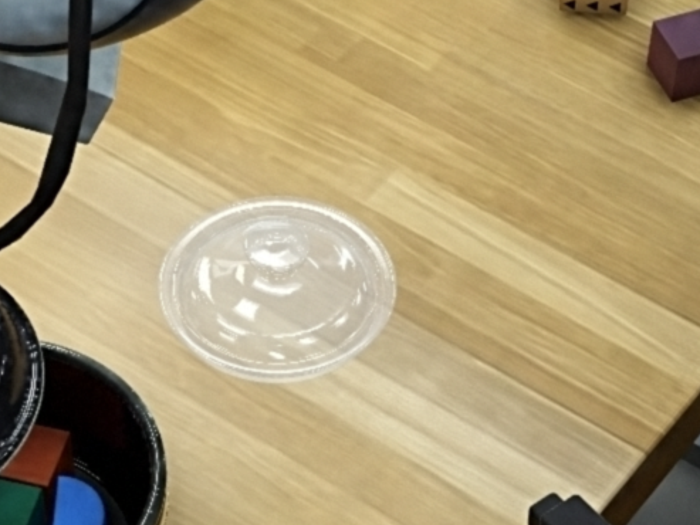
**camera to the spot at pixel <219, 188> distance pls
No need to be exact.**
40 inches

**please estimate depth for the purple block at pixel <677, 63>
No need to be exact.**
41 inches

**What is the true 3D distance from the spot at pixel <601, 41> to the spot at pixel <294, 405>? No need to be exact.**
9 inches

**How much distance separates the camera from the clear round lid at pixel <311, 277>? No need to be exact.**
38 inches

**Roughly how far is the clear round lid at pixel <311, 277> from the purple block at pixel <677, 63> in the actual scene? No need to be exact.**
8 inches

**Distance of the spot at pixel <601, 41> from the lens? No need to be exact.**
43 inches

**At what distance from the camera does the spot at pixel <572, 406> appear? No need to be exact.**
37 inches

